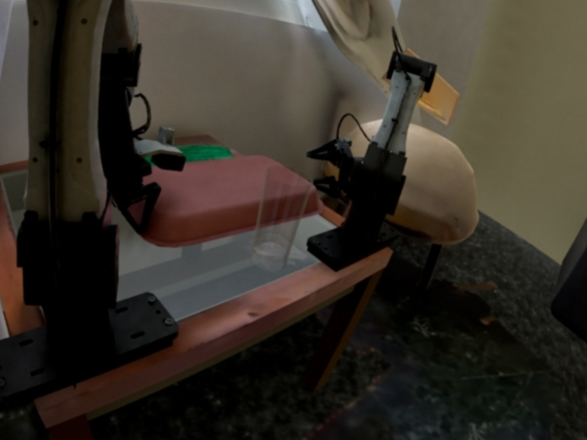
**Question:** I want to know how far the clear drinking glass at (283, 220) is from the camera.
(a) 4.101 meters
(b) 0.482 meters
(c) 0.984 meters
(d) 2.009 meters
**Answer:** b

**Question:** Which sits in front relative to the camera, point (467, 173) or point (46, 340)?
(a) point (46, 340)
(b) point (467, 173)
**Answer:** a

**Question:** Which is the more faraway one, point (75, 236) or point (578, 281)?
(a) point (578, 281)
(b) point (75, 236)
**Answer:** a

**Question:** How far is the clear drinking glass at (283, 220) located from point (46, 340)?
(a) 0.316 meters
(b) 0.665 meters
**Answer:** a

